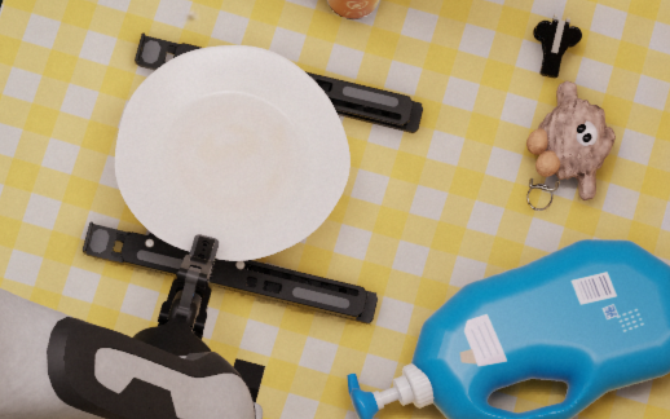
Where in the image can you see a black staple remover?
(565, 38)

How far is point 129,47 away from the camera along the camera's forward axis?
212.1cm

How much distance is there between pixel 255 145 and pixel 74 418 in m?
0.519

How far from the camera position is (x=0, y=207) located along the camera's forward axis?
2.079 metres

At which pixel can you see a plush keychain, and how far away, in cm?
(580, 131), 207.0 cm

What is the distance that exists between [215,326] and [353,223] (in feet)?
0.518

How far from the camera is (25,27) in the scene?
2121mm

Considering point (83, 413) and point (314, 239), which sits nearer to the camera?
point (83, 413)

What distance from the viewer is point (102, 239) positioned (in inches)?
81.39

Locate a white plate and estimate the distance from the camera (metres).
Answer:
(201, 137), 2.051 metres

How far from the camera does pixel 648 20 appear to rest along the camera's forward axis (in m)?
2.154

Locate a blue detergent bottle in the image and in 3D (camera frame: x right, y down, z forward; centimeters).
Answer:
(596,301), at (23.0, 8.1, 202.0)

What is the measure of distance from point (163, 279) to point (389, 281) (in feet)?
0.671

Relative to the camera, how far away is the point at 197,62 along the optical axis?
6.772ft

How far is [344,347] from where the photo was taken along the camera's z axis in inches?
81.28

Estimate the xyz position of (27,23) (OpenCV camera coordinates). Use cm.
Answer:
(-28.4, -17.2, 212.2)

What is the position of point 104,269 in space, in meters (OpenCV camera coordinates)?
(-0.208, 0.054, 2.071)

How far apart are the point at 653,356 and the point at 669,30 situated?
1.080 feet

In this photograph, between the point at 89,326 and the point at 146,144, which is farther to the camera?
the point at 146,144

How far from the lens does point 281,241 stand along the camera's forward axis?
6.582ft

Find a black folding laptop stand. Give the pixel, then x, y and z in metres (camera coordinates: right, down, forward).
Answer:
(348, 304), at (0.012, 0.085, 2.053)
